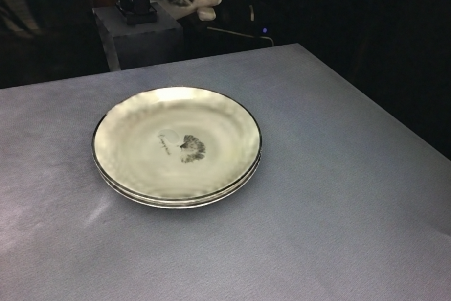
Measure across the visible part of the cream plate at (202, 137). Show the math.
Real size ≈ 17.7 cm
Edges: (91, 144), (261, 144)
Apparent size = 261 − 91 = 170 px
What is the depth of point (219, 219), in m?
0.28
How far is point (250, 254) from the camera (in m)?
0.26
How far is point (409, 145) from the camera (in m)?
0.40
